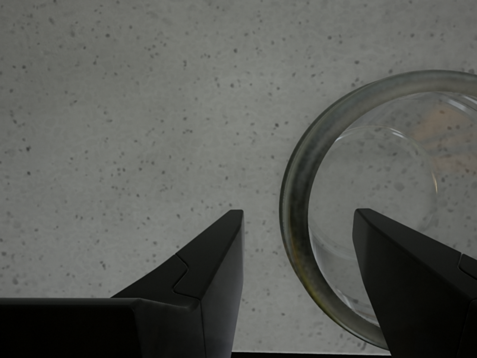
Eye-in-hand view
1. Does reaching point (368, 33) mean moving the hand left or right? Answer in a sentence.
It's right for point (368, 33).
2. How far do I need to slide sideways to line up with point (130, 115) (mm)? Tell me briefly.
76 mm left, approximately.
3. How far to the side of the end effector does point (42, 172) lie (mm)? Answer in a sentence.
It's 123 mm left.
4. how far till the fingertips are even with point (130, 115)
[mm] Tell me briefly.
Roughly 84 mm.
5. What depth does the camera see point (42, 172) at (mm)? Tell me briefly.
Around 191 mm.
